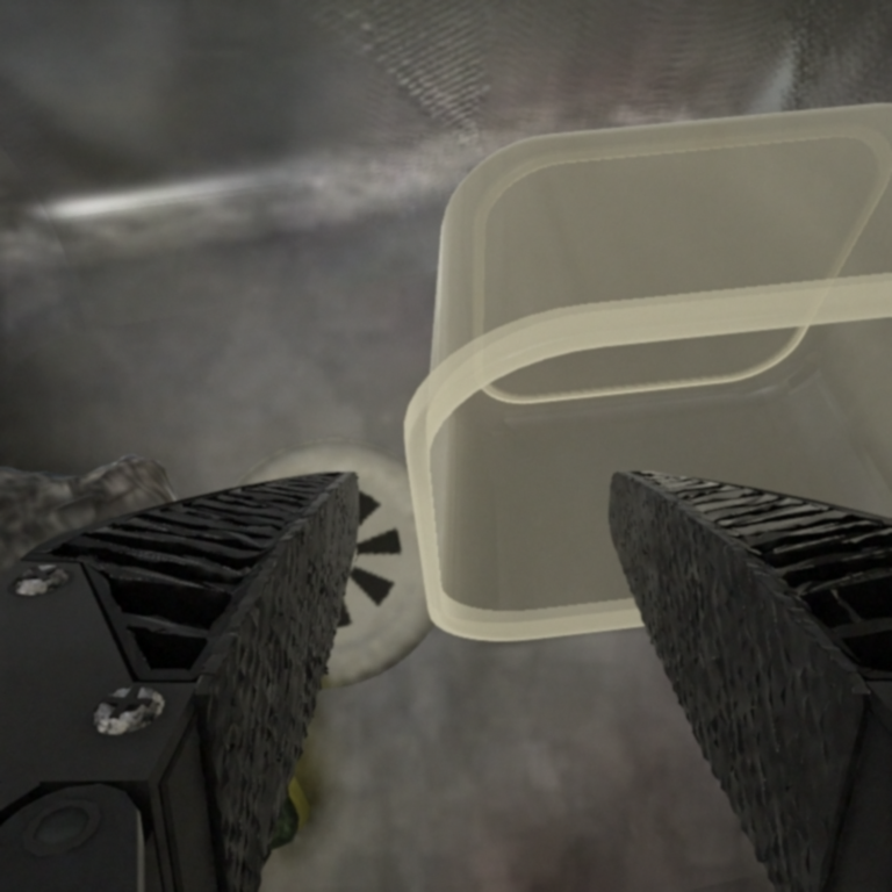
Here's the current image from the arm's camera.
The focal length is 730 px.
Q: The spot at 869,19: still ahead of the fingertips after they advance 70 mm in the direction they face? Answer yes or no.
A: yes
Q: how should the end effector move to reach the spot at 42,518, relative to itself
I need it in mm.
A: 114 mm to the left, 32 mm down, 62 mm forward
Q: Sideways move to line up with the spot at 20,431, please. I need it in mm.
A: 150 mm to the left
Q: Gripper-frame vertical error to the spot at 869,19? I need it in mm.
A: 101 mm up
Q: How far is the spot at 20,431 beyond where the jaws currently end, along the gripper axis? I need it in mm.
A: 119 mm
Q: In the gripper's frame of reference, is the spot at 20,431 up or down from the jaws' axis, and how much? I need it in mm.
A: 26 mm down
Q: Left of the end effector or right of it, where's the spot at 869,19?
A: right
